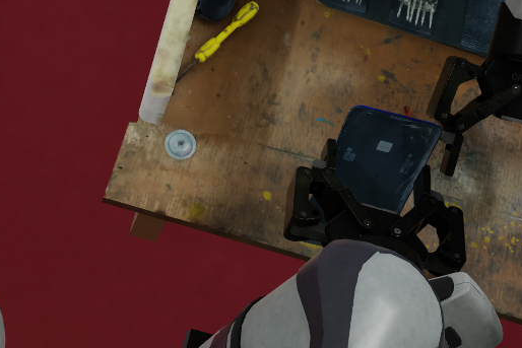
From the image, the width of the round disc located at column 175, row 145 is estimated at three centimetres.
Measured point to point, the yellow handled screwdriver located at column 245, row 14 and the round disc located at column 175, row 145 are sixteen centimetres apart.
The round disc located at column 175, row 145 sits one hundred eleven centimetres from the camera.
